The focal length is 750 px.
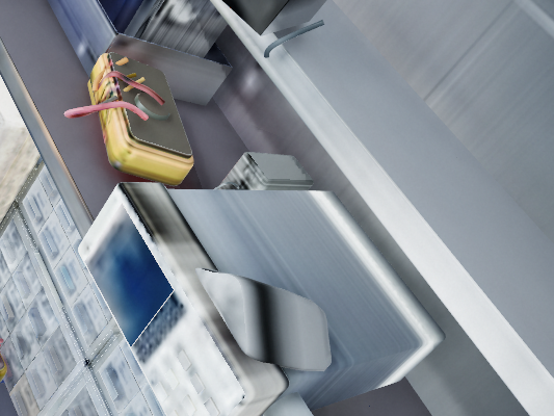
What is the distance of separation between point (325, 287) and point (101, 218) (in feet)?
0.68

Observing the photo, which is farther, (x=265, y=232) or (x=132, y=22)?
(x=132, y=22)

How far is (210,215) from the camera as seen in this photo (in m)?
0.65

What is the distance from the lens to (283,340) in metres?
0.56

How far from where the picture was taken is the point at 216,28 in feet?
3.16

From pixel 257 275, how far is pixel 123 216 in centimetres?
12.1

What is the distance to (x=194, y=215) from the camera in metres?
0.63

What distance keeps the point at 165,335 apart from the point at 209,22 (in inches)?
19.96

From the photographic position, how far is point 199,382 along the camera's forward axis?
0.54m

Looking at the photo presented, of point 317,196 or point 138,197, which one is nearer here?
point 138,197

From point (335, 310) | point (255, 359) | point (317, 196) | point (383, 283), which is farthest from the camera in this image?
point (317, 196)

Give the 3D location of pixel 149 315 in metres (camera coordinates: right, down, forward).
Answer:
(-0.099, 0.084, 0.578)

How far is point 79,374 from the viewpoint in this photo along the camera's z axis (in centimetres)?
92.7

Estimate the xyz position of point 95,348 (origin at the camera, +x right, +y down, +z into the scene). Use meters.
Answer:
(-0.223, 0.172, 0.908)

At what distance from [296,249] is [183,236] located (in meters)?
0.13

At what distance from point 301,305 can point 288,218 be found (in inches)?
6.22

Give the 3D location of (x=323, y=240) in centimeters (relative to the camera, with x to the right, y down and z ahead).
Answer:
(4.6, 3.2, 72.8)

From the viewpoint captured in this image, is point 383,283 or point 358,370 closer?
point 358,370

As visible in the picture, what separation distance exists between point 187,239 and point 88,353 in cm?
39.0

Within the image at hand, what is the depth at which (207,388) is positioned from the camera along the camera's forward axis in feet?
1.76

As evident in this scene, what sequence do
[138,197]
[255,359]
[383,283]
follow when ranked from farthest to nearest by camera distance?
1. [383,283]
2. [138,197]
3. [255,359]

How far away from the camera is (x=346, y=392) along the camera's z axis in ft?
2.22

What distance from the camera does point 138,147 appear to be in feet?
2.48
